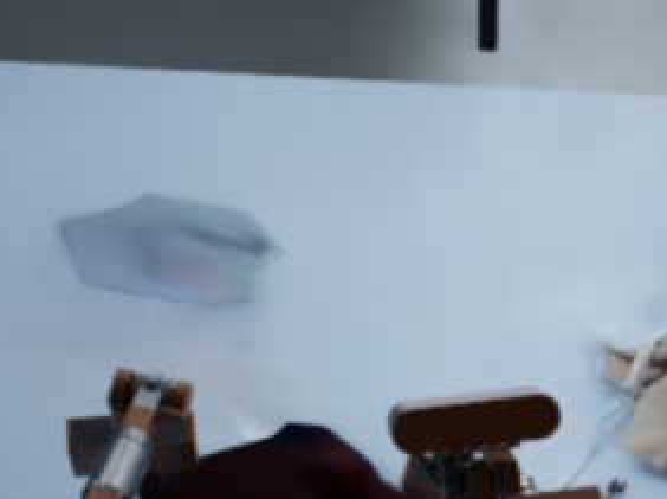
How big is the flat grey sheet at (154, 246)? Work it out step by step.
Real size ≈ 31.2 cm
Opposite edges: (61, 229), (264, 266)
Apparent size = √((264 - 61)² + (266 - 229)²) = 206 px
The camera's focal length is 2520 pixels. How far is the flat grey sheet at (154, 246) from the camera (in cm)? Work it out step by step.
Depth = focal length · real size / apparent size = 2520 · 31.2 / 206 = 381.7 cm
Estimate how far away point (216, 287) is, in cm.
360.5
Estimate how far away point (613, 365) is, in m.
3.461
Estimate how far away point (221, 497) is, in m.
3.289
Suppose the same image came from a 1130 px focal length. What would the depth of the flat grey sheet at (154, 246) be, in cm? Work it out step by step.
Depth = focal length · real size / apparent size = 1130 · 31.2 / 206 = 171.1 cm
